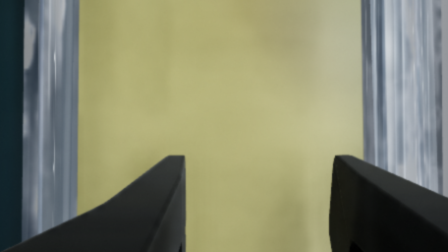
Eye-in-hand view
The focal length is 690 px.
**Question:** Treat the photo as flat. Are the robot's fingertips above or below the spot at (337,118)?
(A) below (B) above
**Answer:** A

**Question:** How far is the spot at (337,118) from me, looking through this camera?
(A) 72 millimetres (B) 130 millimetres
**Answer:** B

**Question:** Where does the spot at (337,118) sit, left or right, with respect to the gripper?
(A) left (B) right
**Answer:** B

